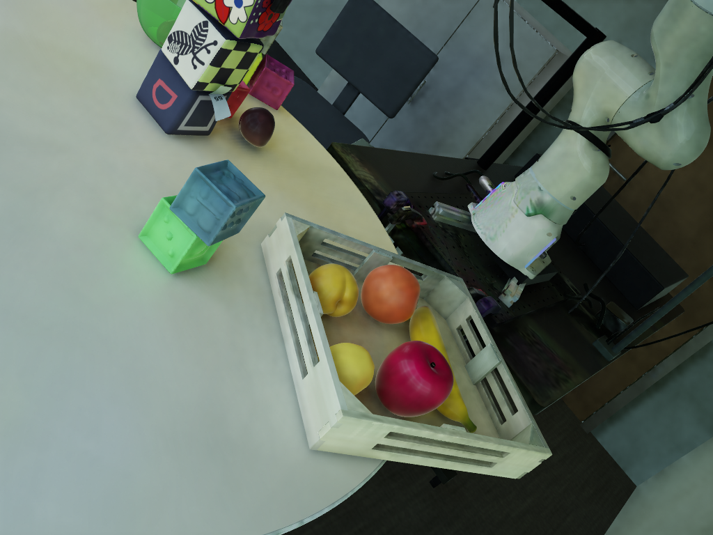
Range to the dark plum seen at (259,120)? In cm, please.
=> 93.8
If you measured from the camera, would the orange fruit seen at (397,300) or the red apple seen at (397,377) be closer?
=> red apple
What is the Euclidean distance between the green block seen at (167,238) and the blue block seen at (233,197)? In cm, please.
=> 8.6
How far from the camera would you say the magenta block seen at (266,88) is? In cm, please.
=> 108.9
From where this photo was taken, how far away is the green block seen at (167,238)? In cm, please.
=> 66.3
